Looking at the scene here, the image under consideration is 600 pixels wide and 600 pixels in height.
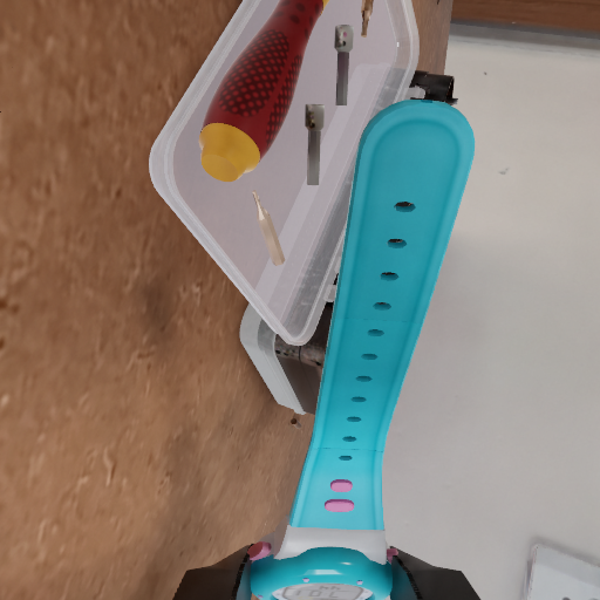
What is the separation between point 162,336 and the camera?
0.538 ft

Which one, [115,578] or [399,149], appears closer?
[399,149]

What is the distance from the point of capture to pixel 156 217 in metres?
0.15

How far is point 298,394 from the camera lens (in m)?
0.25

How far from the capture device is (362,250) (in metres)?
0.09

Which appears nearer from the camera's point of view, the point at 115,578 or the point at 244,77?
the point at 244,77

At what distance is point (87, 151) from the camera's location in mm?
117

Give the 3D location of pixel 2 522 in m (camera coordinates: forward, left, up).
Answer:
(0.120, 0.065, -0.049)

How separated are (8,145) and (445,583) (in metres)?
0.12

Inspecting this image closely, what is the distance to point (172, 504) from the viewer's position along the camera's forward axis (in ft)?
0.65

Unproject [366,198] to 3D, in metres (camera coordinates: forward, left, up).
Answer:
(0.083, -0.010, 0.015)

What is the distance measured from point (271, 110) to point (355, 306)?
0.07 m

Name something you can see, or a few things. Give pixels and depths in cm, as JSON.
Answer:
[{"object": "turquoise digital watch", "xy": [339, 520], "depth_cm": 13.3}]

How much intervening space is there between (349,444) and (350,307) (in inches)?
1.65

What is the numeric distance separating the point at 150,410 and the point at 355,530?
72 millimetres

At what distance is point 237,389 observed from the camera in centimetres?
23.1

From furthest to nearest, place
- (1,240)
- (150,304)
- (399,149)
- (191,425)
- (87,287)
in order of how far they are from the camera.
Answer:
1. (191,425)
2. (150,304)
3. (87,287)
4. (1,240)
5. (399,149)

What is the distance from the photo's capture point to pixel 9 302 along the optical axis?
0.352ft
